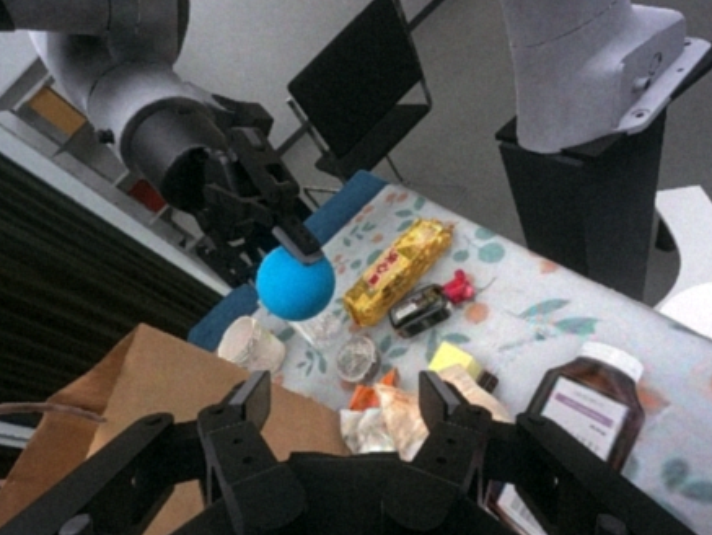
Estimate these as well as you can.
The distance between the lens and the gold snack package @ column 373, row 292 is 41.0 centimetres.
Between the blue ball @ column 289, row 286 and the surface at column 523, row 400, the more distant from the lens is the surface at column 523, row 400.
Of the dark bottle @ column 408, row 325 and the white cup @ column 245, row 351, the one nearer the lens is the dark bottle.
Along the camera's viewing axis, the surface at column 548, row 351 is 30.0 centimetres out.
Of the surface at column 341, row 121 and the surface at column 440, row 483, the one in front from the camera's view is the surface at column 440, row 483.
